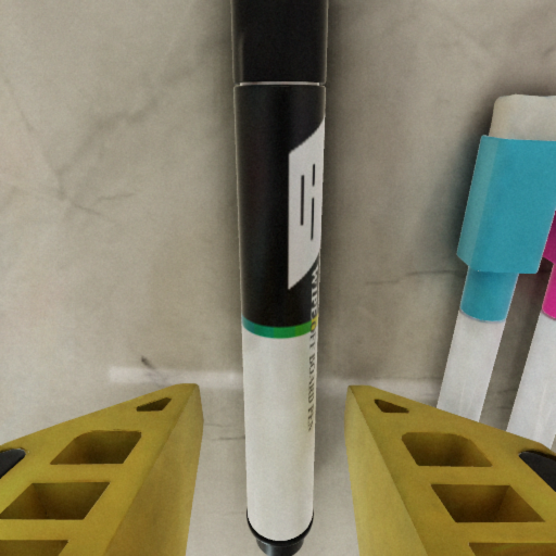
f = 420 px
How much up-down offset separates the point at column 78, row 35 from the TCP's approach line in the tool frame? Answer: Up: 7.1 cm.
Alignment to the point at column 154, row 0, two components please: lateral and vertical. Answer: Left: 2.0 cm, then up: 7.6 cm.
If the gripper moves 3 cm in the direction it points, is it still short of the point at column 78, row 35, or not? Answer: No.
